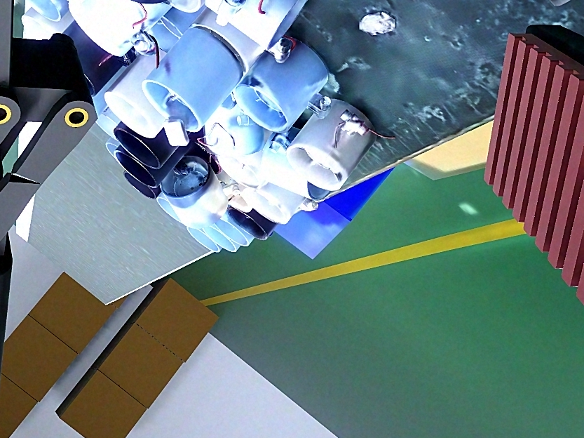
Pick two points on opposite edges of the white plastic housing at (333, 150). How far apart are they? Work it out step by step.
Physical size ~ 7.7 cm
Edge pixels: (310, 182), (363, 113)
Size in the image = sqrt((363 - 310)**2 + (182 - 113)**2) = 87 px
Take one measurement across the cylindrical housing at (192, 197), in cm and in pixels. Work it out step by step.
Physical size ~ 6.2 cm
Edge pixels: (177, 216), (214, 172)
Size in the image = sqrt((214 - 177)**2 + (216 - 172)**2) = 57 px
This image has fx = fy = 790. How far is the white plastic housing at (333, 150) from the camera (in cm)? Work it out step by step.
Depth = focal length * physical size / size in the image = 790 * 7.7 / 87 = 69.9 cm
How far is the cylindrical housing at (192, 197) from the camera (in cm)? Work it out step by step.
Depth = focal length * physical size / size in the image = 790 * 6.2 / 57 = 85.9 cm
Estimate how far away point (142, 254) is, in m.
1.712
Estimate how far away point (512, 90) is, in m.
0.105
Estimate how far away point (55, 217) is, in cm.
203.2
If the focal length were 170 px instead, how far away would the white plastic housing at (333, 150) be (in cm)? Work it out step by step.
Depth = focal length * physical size / size in the image = 170 * 7.7 / 87 = 15.0 cm
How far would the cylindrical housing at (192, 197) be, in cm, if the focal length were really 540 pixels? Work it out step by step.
Depth = focal length * physical size / size in the image = 540 * 6.2 / 57 = 58.7 cm
